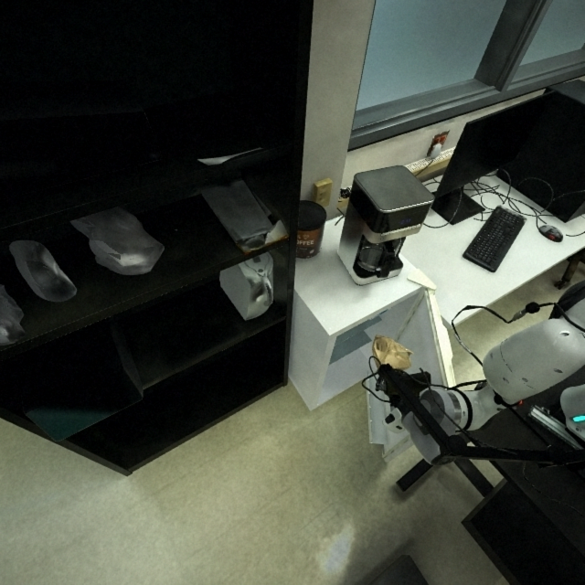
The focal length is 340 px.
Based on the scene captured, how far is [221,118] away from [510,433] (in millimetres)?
1167

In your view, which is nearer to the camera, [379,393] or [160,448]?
[160,448]

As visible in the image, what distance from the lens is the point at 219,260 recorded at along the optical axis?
916mm

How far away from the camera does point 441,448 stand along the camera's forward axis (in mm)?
675

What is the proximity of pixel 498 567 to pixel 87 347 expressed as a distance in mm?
1746

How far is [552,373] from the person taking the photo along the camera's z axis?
0.587 meters

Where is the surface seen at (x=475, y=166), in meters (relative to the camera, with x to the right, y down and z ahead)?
(0.841, -0.577, 1.559)

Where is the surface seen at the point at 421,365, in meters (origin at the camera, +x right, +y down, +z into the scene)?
(0.492, 0.276, 1.292)

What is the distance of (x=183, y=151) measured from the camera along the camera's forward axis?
722 mm

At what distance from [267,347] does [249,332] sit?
596 mm

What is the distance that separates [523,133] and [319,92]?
3.795 feet

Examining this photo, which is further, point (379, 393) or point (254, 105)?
point (379, 393)

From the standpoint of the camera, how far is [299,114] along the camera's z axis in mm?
708

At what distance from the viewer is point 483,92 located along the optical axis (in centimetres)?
168.9

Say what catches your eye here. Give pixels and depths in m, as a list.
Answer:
- black keyboard (493, 236): 1.624 m
- black monitor (486, 148): 1.498 m

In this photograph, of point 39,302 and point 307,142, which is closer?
point 39,302

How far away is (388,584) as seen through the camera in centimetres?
134.4

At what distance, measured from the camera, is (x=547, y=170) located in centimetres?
172.8
